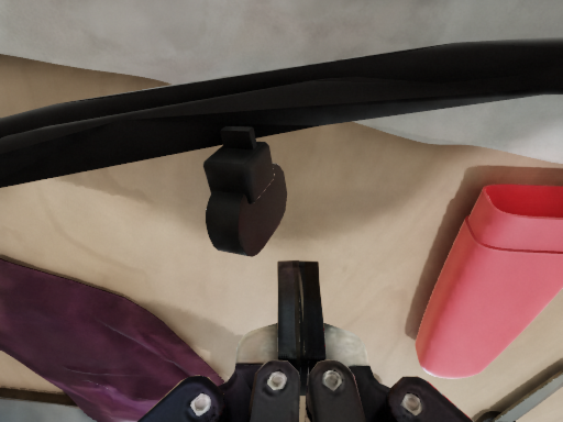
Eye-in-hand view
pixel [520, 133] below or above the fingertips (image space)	above
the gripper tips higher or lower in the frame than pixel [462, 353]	higher
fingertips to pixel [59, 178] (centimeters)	10
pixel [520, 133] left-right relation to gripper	right
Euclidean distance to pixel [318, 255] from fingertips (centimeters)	3
